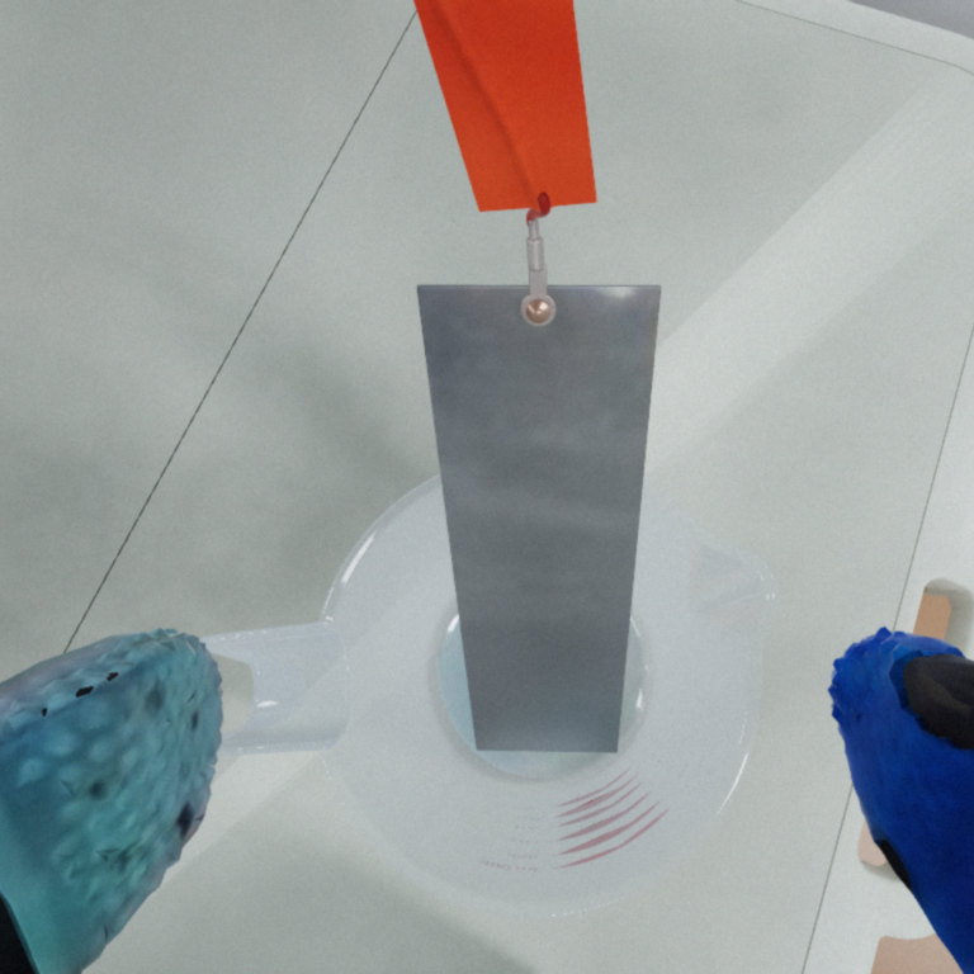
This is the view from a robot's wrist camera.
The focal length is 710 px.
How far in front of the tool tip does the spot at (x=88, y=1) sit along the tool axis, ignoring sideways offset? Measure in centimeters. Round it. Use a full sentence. The fingertips would come level with the spot at (x=88, y=1) after a forward move of 29 cm.
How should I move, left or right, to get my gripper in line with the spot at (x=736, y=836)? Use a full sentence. To bring the tool in line with the spot at (x=736, y=836), nudge it right.
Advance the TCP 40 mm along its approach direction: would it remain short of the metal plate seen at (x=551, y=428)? Yes
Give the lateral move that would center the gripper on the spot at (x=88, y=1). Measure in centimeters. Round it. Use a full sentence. Taken left-right from the claw, the spot at (x=88, y=1) is located 19 cm left.
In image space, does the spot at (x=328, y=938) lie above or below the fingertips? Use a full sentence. The spot at (x=328, y=938) appears below the fingertips in the image.
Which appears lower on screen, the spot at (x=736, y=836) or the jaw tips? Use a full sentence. The spot at (x=736, y=836) is lower in the photo.
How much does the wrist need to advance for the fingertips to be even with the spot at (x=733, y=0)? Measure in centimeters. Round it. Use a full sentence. Projected onto the approach axis, the distance from the fingertips to the spot at (x=733, y=0) comes to 30 cm.
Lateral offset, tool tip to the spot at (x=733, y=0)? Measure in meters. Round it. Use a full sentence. The left-right offset of the spot at (x=733, y=0) with respect to the end effector is 0.08 m right.
